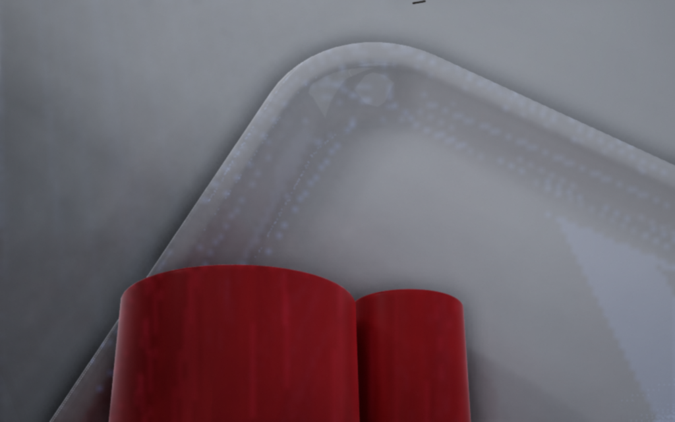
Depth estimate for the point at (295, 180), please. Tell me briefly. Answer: About 189 mm from the camera.
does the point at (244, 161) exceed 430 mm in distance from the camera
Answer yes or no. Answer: no
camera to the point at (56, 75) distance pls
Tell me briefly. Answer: Estimated at 201 mm.
